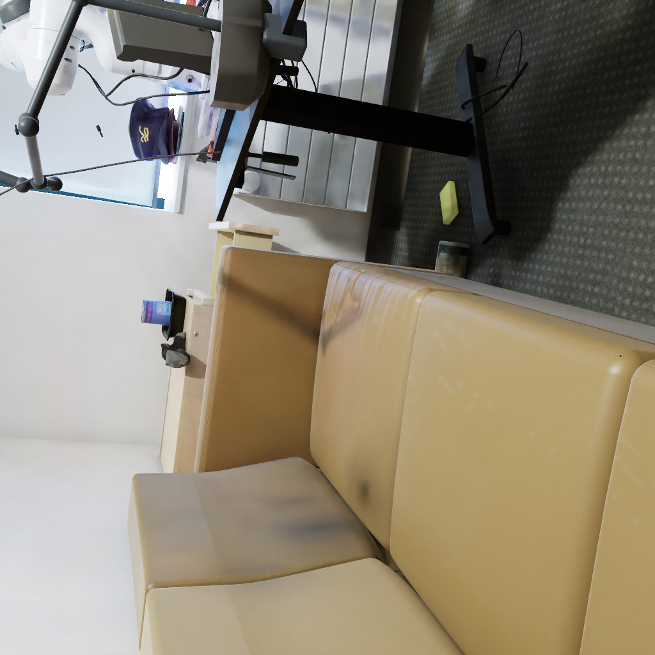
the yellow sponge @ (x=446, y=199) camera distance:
2.33m
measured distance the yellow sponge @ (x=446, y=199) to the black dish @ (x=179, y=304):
0.85m
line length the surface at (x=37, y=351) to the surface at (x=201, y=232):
0.64m
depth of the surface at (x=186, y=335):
2.21m
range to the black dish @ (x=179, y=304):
2.26m
